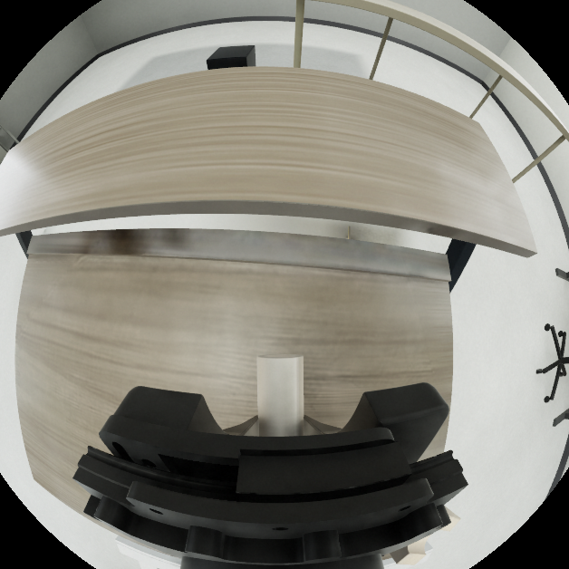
does the camera sit more than 88 mm from the tall wooden cylinder at pixel (284, 400) yes
Depth-wise, which is further back, the spot at pixel (284, 419) or the spot at pixel (362, 415)? the spot at pixel (284, 419)
Estimate the camera's range to the spot at pixel (300, 453). 33 mm
How far is the spot at pixel (389, 503) away from the tall wooden cylinder at pixel (284, 400)? 108 mm
